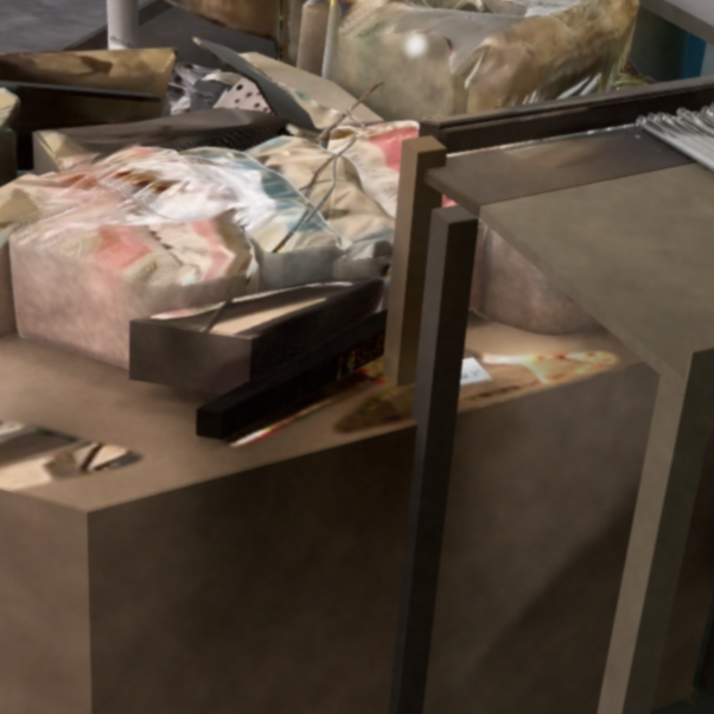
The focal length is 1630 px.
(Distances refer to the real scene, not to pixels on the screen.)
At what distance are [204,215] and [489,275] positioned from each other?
30.1 centimetres

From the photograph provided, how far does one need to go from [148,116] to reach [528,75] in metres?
0.460

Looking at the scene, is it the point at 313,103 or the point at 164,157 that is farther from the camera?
the point at 313,103

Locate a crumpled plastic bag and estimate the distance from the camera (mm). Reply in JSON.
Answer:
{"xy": [163, 189], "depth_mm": 1583}

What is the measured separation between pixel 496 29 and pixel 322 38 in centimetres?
34.5

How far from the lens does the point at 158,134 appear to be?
1.691 meters

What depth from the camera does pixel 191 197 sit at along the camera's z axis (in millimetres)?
1573

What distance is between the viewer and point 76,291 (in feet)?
5.028

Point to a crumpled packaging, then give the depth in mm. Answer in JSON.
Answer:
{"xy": [176, 262], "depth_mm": 1497}

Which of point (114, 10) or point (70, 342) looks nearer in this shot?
point (70, 342)

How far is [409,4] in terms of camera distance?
1810 millimetres

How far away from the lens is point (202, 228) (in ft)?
5.084

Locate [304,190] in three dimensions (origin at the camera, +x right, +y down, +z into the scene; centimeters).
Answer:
(-5.3, -16.9, 164.4)

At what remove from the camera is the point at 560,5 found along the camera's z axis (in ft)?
6.181

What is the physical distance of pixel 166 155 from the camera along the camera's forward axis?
5.436 feet

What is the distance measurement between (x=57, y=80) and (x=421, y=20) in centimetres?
43.1

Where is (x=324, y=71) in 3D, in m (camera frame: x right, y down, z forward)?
(-0.039, -0.339, 1.930)

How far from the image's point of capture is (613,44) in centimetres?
190.0
